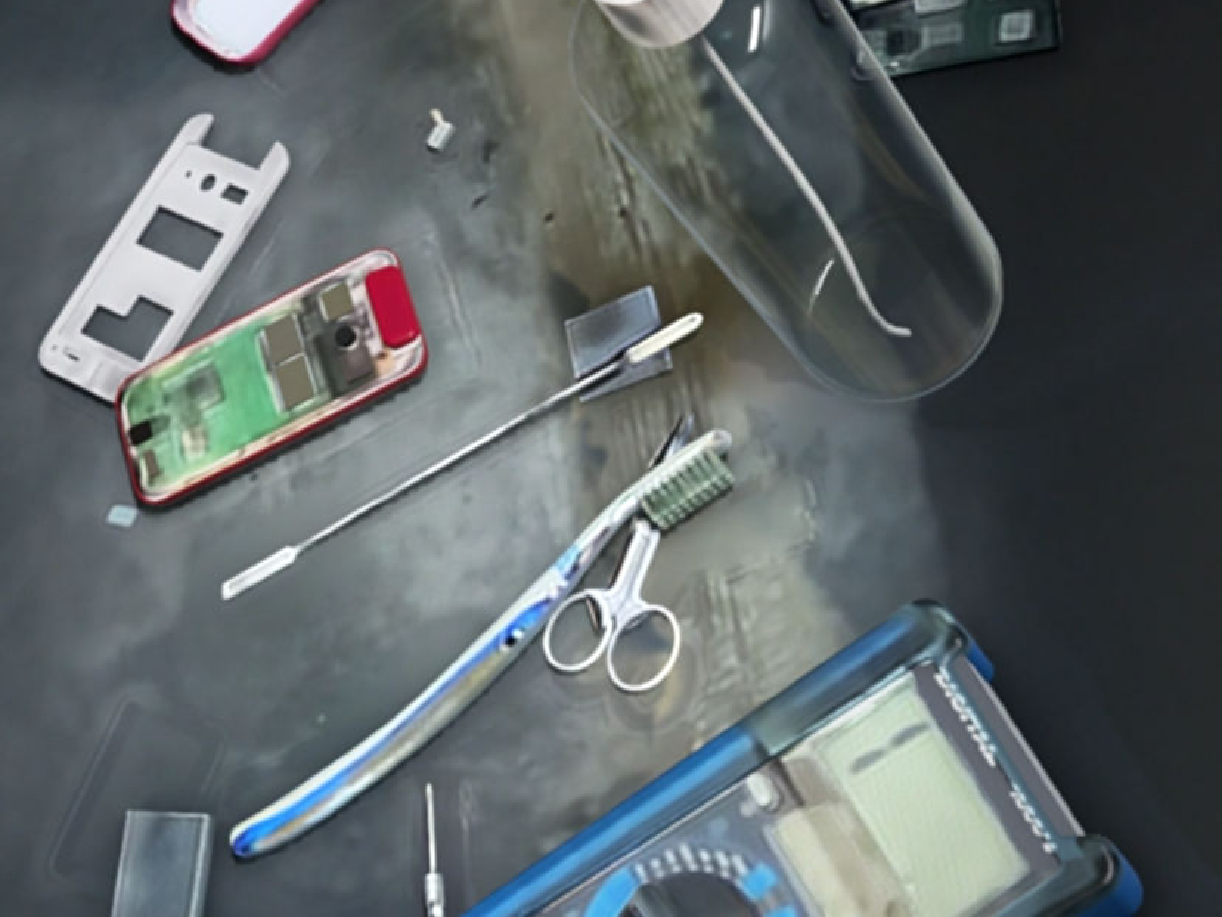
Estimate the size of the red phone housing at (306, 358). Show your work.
Physical size ≈ 11.1 cm
Edge pixels: (126, 451), (413, 303)
Size in the image = √((413 - 126)² + (451 - 303)²) = 323 px
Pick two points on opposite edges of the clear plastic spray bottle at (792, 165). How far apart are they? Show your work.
Physical size ≈ 6.6 cm
Edge pixels: (695, 238), (895, 90)
Size in the image = √((895 - 695)² + (238 - 90)²) = 249 px
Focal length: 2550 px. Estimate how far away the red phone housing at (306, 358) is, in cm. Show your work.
Depth = focal length × physical size / size in the image = 2550 × 11.1 / 323 = 87.6 cm
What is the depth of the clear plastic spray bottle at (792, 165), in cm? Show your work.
Depth = focal length × physical size / size in the image = 2550 × 6.6 / 249 = 67.6 cm
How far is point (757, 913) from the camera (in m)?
0.68
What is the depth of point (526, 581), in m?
0.78
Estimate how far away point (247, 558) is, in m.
0.82
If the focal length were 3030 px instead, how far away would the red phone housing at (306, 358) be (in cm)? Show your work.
Depth = focal length × physical size / size in the image = 3030 × 11.1 / 323 = 104.1 cm
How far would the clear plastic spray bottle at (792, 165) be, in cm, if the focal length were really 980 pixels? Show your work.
Depth = focal length × physical size / size in the image = 980 × 6.6 / 249 = 26.0 cm
